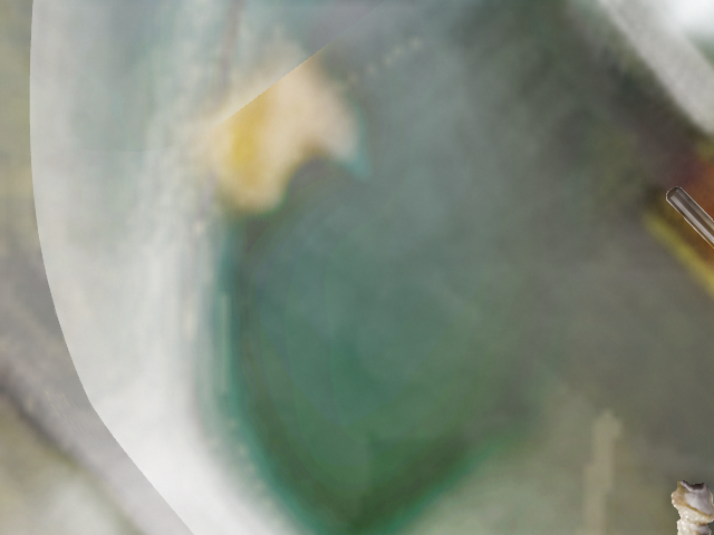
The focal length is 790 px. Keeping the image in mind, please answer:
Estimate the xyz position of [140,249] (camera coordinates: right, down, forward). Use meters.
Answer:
(-0.034, -0.003, 0.125)

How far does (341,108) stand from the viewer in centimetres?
13.3

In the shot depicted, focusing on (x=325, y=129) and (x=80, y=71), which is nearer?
(x=80, y=71)

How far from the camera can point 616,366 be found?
0.135m

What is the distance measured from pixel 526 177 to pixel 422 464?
5.2 cm

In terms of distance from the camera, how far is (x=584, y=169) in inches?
5.39

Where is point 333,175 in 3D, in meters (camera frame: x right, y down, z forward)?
(-0.004, -0.016, 0.134)

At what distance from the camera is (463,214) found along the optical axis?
0.136 m

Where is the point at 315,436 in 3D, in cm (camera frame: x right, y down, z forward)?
(-0.7, 2.9, 13.5)

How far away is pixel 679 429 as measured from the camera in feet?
0.442

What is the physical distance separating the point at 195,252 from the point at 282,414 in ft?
0.102

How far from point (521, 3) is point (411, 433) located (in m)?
0.076

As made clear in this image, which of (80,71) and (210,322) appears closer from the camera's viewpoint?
(80,71)

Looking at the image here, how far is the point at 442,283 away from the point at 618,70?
4.7cm

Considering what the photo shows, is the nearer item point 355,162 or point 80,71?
point 80,71

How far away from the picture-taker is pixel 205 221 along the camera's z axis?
0.131m

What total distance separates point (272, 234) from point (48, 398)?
0.043 m

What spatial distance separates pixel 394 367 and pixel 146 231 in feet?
0.154

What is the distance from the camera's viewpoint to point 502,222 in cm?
13.6

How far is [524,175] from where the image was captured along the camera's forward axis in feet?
0.448

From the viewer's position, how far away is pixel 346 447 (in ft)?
0.442
